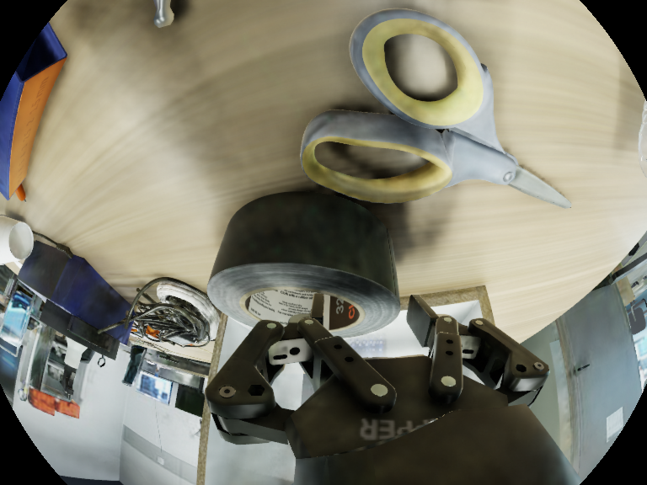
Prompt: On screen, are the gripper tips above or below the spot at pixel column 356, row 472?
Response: The gripper tips appear above the spot at pixel column 356, row 472 in the shot.

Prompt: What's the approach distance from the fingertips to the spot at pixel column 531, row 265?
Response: Approx. 2 centimeters.

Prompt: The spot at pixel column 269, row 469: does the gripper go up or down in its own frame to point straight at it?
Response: Go down.

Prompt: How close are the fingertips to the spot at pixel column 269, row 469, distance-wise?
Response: Around 36 centimeters to the spot at pixel column 269, row 469.

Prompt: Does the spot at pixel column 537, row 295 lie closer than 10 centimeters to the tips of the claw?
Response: no

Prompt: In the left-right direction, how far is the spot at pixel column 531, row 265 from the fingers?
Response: 18 centimeters right, more or less.

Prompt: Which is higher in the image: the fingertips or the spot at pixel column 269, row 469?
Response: The fingertips are higher in the image.

